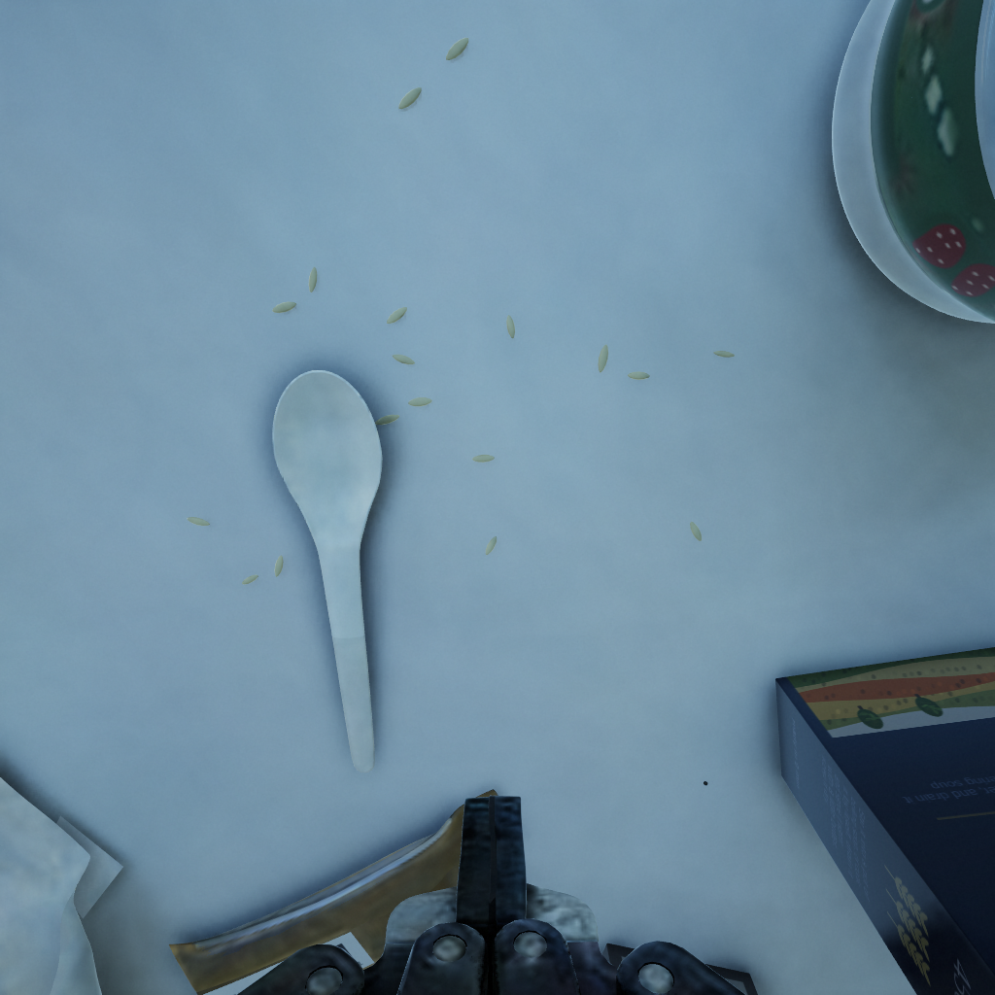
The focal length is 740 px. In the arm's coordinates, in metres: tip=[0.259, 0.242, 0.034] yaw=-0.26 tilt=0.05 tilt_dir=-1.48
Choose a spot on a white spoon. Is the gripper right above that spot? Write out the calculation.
White spoon: pixel (314, 445)
Spot straight below the gripper: (488, 622)
Gap right in the image ≈ -0.057 m
Gap up in the image ≈ 0.066 m
Image right, in the arm's axes = (cos(yaw), sin(yaw)) = (cos(-0.26), sin(-0.26)) = (0.966, -0.257)
Image up, in the arm's axes = (-sin(yaw), cos(yaw)) = (0.257, 0.966)
Move = gap right × image right + gap up × image up = -0.057 × (0.966, -0.257) + 0.066 × (0.257, 0.966) = (-0.038, 0.078) m
New position = tip + move = (0.259, 0.242) + (-0.038, 0.078) = (0.221, 0.320) m
Length of the move = √((-0.038)² + 0.078²) = 0.087 m
Lined up (within 0.02 m)? 0.087 ≥ 0.02, so no
